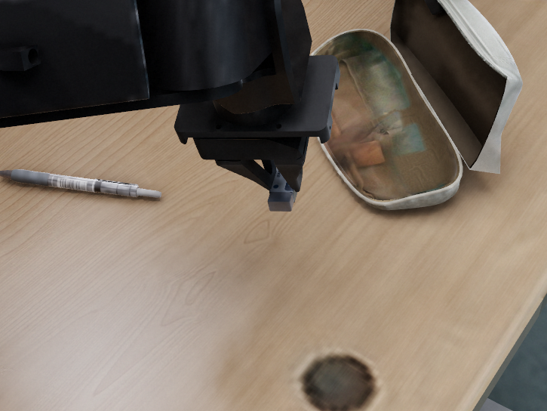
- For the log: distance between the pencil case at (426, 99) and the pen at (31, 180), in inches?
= 13.7
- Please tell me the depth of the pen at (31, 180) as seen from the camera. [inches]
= 30.3
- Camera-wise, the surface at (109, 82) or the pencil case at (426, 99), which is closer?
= surface at (109, 82)
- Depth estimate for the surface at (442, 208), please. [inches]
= 29.2
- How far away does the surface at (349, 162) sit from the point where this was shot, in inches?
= 30.6
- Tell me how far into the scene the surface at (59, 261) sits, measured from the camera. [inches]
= 28.0
